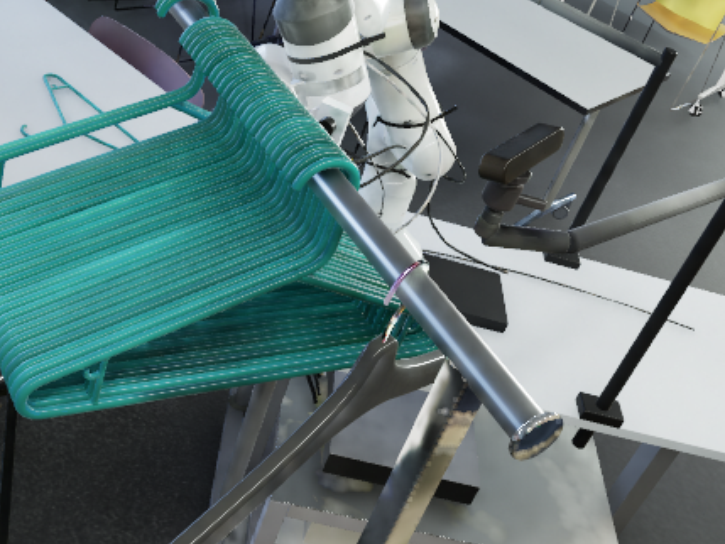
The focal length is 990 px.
Can you estimate how far pixel x=284, y=301 is from pixel x=506, y=321 in cm?
about 123.3 centimetres
what depth is the teal hangers at x=146, y=396 at
(Unit: cm)
about 78.8 centimetres
What's the camera's distance to the dark hanger at x=374, y=360 in cm?
about 69.1 centimetres
Tell me the distance from the viewpoint to the metal clothes rack at x=457, y=399. (Unit: cm)
about 61.8 centimetres
Determine whether pixel x=107, y=323 or pixel x=465, y=443 is closer to the camera.
pixel x=107, y=323
Which is the more faraway one, pixel x=264, y=402 or the teal hanger at x=308, y=217?
pixel x=264, y=402
